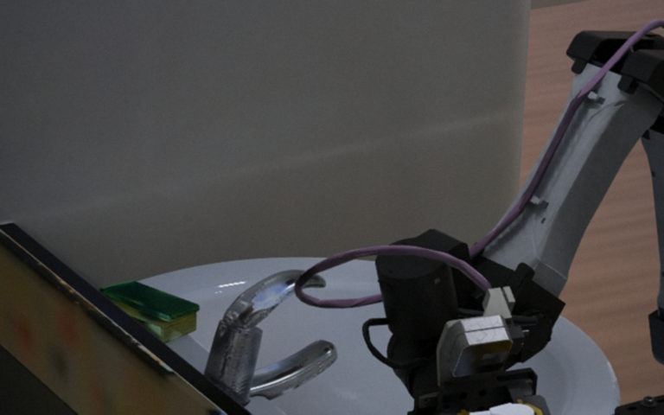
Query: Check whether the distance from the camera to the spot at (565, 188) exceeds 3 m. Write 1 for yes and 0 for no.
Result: 0
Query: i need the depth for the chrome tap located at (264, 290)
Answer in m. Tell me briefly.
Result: The depth is 2.53 m.
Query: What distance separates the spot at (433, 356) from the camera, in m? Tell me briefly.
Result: Its depth is about 2.00 m.
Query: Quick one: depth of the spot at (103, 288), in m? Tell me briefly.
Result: Maybe 2.72 m.
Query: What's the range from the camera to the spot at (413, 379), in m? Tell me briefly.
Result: Looks like 2.00 m.
